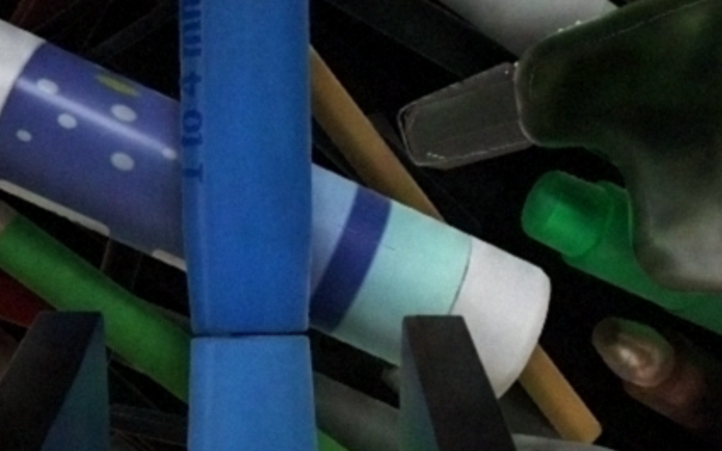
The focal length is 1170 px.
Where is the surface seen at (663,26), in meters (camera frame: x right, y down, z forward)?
(0.044, -0.029, 0.176)

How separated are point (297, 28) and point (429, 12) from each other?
0.049 m

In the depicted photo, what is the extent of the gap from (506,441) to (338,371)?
0.410ft

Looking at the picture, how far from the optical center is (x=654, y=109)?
0.177 meters

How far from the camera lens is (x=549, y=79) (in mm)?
180

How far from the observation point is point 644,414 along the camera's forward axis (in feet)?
0.752

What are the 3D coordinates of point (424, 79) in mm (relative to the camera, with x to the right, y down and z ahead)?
(12, -27, 219)

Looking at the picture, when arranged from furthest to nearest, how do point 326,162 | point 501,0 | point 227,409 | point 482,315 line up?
point 326,162 → point 501,0 → point 482,315 → point 227,409

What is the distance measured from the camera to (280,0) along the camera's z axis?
15.3cm

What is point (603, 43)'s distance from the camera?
0.583ft

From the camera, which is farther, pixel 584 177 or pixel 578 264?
pixel 584 177

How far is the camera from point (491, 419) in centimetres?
10.5

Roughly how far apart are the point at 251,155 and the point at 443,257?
0.037 metres

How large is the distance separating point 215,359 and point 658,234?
0.072 m

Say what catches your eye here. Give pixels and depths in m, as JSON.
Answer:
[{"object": "blue glue stick", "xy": [116, 189], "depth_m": 0.165}]

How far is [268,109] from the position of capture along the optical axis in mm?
150

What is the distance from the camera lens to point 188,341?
7.27 inches

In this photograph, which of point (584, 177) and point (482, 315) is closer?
point (482, 315)
